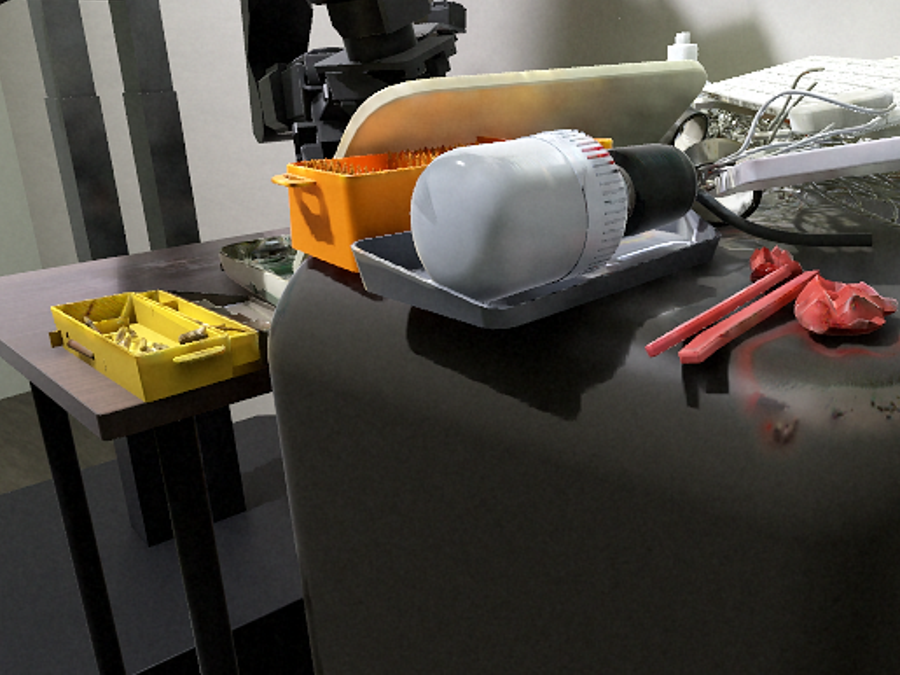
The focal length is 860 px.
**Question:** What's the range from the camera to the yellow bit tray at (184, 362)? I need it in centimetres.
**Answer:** about 46.2 cm

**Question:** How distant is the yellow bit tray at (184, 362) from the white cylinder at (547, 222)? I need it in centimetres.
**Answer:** about 25.4 cm

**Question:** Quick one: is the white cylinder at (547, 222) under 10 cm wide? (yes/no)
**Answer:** yes

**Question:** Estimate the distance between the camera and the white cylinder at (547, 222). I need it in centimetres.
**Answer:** about 30.6 cm

